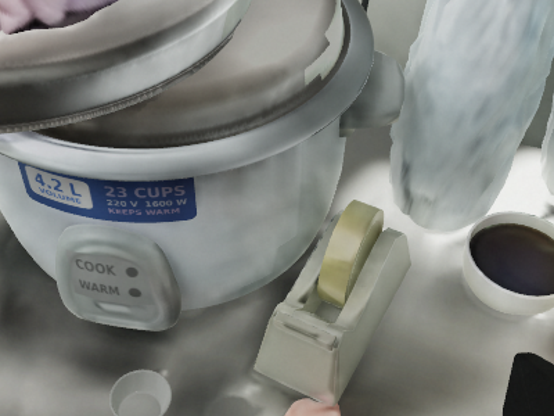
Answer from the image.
Q1. In terms of distance to the camera, which is greater: the tape dispenser at column 371, row 271 or the white rice cooker at column 184, row 200?
A1. tape dispenser

Q2. In terms of distance to the camera, which is greater: pixel column 128, row 207 or the large white plastic bag at column 475, row 101?
A2. large white plastic bag at column 475, row 101

Q3. In terms of distance to the camera, which is greater: pixel column 211, row 243 or pixel column 189, row 10?
A3. pixel column 211, row 243

Q4. In terms of distance to the camera, which is greater: pixel column 60, row 230 or pixel column 93, row 52?
A4. pixel column 60, row 230

Q5. In terms of distance to the camera, which is greater: pixel column 381, row 113 or pixel column 248, row 74?
A5. pixel column 381, row 113

